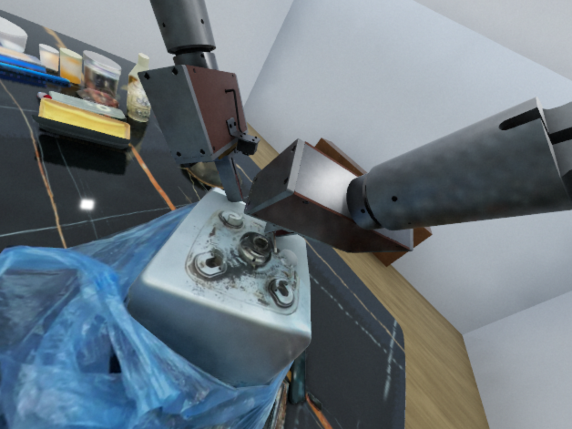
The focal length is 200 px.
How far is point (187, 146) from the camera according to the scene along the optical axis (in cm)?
20.5

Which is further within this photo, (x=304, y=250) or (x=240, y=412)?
(x=304, y=250)

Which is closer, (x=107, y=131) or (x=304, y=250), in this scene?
(x=304, y=250)

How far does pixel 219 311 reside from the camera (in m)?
0.193

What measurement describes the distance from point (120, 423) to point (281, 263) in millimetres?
199

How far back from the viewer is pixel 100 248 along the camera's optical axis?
0.233 meters

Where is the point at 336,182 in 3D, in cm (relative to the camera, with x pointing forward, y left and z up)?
(15.6, -4.0, 2.5)

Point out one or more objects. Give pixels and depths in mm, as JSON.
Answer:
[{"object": "open glasses case", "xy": [89, 122], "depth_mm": 531}, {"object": "dark phone", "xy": [300, 376], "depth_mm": 378}, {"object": "small jar", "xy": [67, 72], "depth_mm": 609}]

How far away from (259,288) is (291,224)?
0.288 feet

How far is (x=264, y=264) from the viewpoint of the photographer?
10.28 inches

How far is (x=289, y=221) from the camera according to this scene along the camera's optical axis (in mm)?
191

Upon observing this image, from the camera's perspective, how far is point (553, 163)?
0.074 m

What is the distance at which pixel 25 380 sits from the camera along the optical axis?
0.499 feet

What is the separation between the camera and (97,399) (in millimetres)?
155

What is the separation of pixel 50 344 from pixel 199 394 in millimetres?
129

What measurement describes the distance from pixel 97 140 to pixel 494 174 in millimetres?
730

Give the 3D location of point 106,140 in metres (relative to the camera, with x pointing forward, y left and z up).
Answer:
(0.487, 0.436, 0.178)

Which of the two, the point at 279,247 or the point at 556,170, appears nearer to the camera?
the point at 556,170
